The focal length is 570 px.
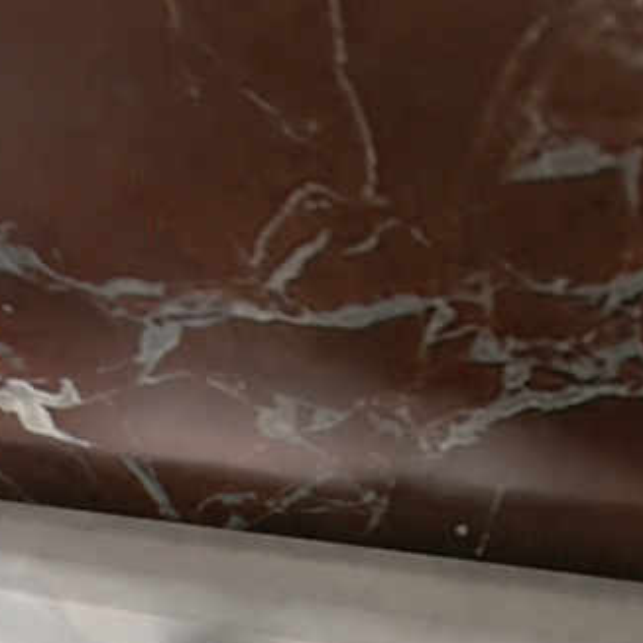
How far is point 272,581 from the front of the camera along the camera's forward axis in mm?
86

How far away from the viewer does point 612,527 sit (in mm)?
80

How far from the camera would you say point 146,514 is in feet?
0.375

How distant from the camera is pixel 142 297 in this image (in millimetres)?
102

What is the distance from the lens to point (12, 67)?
0.100m

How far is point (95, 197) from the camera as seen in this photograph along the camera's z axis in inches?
3.94

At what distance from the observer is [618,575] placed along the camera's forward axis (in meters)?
0.081

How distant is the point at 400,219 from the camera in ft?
0.273

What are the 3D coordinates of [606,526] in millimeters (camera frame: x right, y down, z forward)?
(47, 34, 80)

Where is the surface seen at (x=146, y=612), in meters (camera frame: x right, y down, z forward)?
(-0.026, 0.047, 0.090)

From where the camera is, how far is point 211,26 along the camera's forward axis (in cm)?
8.8
